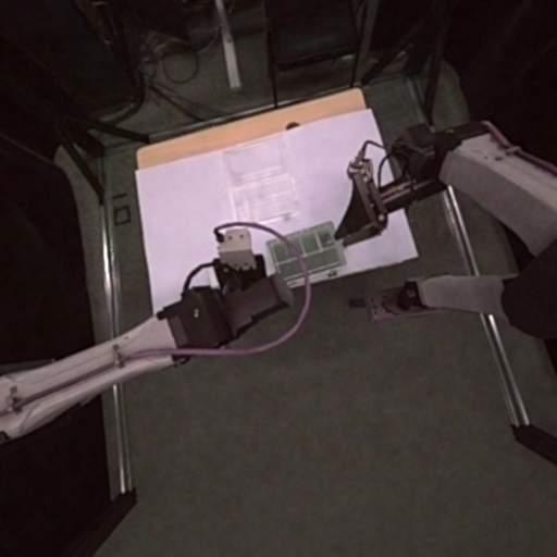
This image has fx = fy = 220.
Q1. Does the camera see pixel <255, 100> from a shorter distance than the folding chair seen at <313, 20>?
A1. nope

Q2. Find the depth of pixel <534, 307>.
A2. 23.3 cm

Q3. Please report the distance between the lens and pixel <428, 27>.
A3. 111.5 cm

Q4. Is the separation between pixel <203, 390> and the camera under 270 cm?
A4. yep

Q5. What's the as-the-crow-flies distance from the folding chair seen at <313, 20> to pixel <428, 27>?
A5. 61.2 cm

Q6. Next, the distance between pixel <368, 508> and pixel <332, 511>.
A6. 18.0 cm

Q7. Compute the norm of the vector from pixel <255, 100> to pixel <33, 102>.
A7. 115.1 cm

Q8. depth of pixel <368, 508>
A8. 111.1 cm

